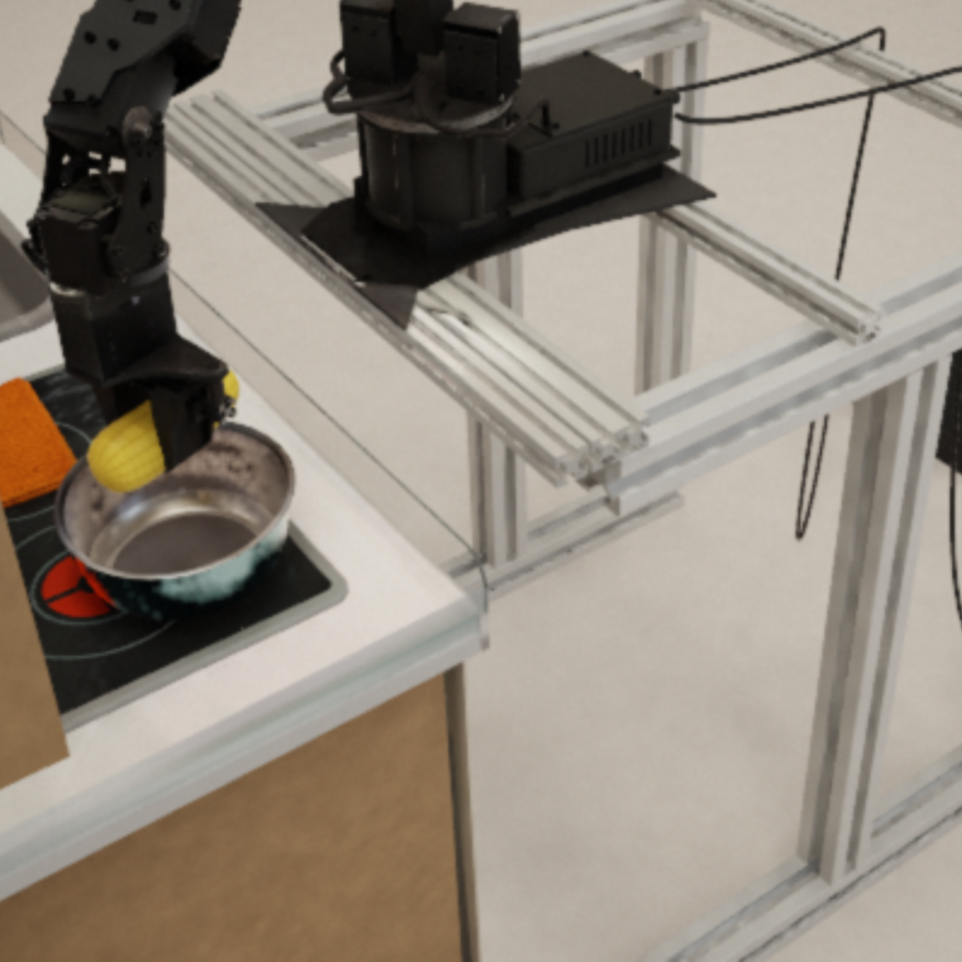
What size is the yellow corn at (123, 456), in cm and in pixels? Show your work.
True size ~ 3.3 cm
Endpoints: (94, 475), (156, 436)
Apparent size = sqrt((156 - 94)**2 + (475 - 436)**2) = 73 px
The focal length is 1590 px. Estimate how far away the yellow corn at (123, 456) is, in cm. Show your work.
Distance = focal length * true size / apparent size = 1590 * 3.3 / 73 = 71.9 cm
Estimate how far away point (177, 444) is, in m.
0.74
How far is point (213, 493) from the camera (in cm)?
83.4
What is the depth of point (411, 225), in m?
0.94
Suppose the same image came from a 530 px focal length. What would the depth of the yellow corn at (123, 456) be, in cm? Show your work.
Distance = focal length * true size / apparent size = 530 * 3.3 / 73 = 24.0 cm
